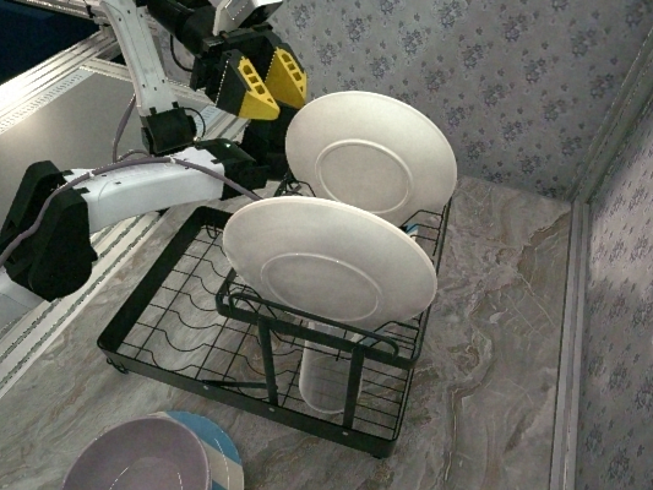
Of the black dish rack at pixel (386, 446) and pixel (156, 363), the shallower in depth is the black dish rack at pixel (386, 446).
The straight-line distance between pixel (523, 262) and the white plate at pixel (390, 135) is 48.7 centimetres.
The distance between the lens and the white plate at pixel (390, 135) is 49.4 centimetres.
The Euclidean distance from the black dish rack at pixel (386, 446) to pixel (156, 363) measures 32.8 centimetres.
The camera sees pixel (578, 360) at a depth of 74.1 centimetres.
